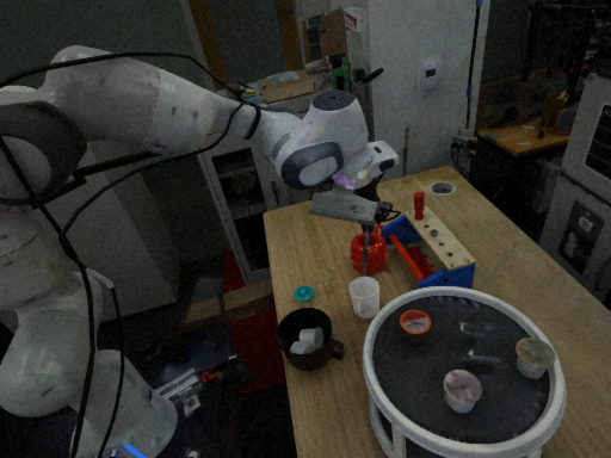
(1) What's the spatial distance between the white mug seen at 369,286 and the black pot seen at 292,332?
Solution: 22.5 cm
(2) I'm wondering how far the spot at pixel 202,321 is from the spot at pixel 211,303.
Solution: 13.3 cm
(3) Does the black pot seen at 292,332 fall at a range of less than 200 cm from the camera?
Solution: yes
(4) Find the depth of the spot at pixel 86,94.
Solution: 40.9 cm
